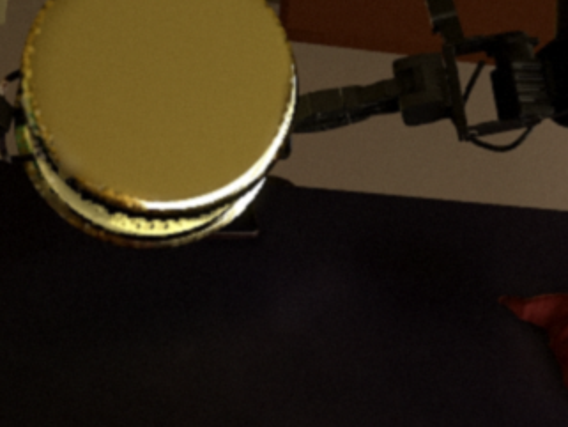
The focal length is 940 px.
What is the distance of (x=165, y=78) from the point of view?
83.0cm

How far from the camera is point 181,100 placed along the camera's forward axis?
0.83 meters

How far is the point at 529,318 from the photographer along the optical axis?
1.12 m

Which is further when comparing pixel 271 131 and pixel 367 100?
pixel 367 100

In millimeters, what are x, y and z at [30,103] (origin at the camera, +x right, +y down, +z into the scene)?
(-217, -94, 806)

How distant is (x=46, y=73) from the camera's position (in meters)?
0.81

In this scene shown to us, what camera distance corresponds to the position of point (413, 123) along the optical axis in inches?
40.67

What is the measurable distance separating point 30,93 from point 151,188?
13.1cm

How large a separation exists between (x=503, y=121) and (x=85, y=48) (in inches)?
16.64

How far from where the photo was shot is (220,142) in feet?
2.74

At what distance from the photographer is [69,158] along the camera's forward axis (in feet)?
2.64

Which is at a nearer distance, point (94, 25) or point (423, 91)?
point (94, 25)

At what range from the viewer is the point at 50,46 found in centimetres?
81.2

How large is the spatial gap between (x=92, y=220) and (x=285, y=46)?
269 millimetres

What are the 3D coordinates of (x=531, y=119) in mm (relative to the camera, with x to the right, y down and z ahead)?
(253, -96, 956)

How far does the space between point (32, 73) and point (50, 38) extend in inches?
1.37

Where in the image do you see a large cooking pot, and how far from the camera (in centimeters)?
(140, 147), 81.9 centimeters
